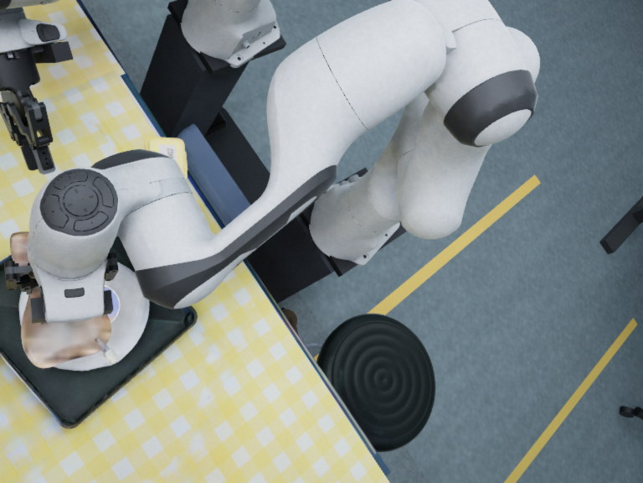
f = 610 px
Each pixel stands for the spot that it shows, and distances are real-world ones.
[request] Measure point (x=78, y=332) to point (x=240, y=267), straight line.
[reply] Approximately 36.8 cm.
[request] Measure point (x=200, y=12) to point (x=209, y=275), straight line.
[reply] Approximately 73.9 cm.
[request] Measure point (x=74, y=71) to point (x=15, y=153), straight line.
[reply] Approximately 19.9 cm.
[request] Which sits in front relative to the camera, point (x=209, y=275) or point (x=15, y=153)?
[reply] Point (x=209, y=275).
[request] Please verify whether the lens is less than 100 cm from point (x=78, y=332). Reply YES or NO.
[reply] YES.
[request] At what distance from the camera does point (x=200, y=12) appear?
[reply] Approximately 119.8 cm.
